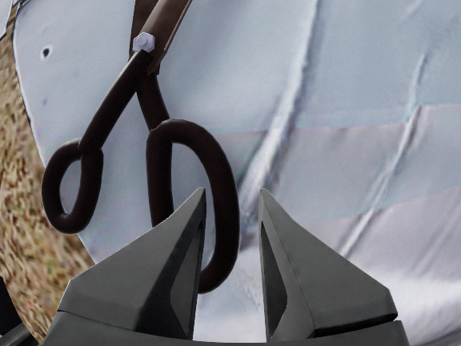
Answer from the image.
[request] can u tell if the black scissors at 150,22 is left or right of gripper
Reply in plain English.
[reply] For the black scissors, it's left.
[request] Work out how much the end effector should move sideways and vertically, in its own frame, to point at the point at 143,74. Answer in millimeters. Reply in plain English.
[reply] It's 45 millimetres left and 51 millimetres up.
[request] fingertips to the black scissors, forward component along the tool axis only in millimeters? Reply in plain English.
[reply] 52 millimetres more.
